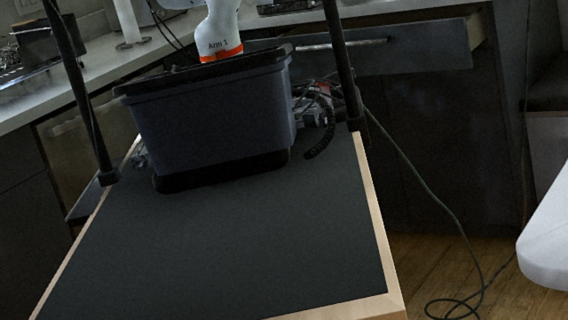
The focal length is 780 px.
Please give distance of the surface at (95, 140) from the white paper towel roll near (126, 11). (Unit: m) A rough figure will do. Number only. 1.2
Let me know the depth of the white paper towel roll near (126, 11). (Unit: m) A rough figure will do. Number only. 2.9
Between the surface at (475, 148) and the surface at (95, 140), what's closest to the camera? surface at (95, 140)
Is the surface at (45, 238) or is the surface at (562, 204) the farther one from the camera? surface at (45, 238)
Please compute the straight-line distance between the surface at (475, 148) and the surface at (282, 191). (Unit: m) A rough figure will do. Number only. 1.2
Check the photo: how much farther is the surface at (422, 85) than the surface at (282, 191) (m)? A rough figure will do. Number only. 1.1
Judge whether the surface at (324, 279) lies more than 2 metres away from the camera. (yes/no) no
